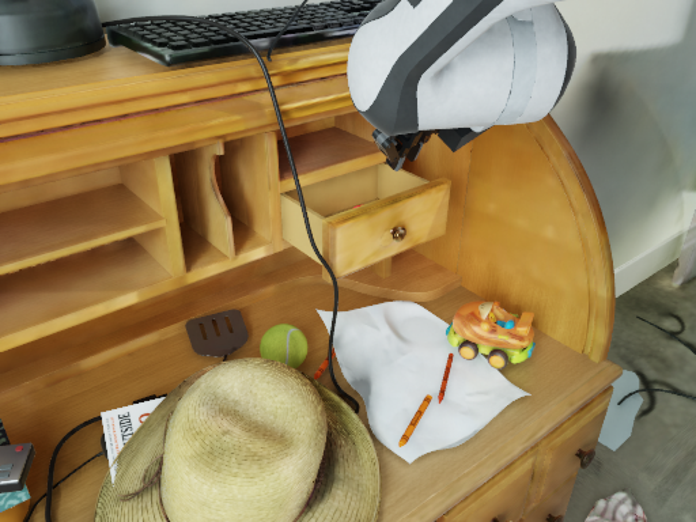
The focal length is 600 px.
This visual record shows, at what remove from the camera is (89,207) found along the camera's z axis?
729 mm

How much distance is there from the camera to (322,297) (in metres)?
0.99

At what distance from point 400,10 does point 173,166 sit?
51.2 cm

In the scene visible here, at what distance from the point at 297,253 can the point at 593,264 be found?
48.5cm

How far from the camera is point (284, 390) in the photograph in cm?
62.6

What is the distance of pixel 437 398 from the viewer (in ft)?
2.58

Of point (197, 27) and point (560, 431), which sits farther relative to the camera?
point (560, 431)

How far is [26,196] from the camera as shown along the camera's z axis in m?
0.73

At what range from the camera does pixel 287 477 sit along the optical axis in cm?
56.2

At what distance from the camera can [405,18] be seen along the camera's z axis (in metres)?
0.40

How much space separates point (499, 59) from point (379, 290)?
58.2 centimetres

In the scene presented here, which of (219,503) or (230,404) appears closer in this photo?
(219,503)

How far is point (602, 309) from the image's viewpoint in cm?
81.9

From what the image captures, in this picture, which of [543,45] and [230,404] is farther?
[230,404]

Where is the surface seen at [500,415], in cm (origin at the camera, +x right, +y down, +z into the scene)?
(19.6, 19.8, 76.5)

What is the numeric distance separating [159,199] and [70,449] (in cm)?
31.9

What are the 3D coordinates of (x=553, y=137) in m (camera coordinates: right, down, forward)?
(0.275, -0.164, 0.795)

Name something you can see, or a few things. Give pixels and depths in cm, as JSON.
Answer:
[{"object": "white book", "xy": [123, 430], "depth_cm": 67.6}, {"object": "orange toy", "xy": [506, 329], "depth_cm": 83.7}, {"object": "spatula", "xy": [204, 347], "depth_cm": 86.7}, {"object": "white paper sheet", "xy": [384, 363], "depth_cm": 83.9}]
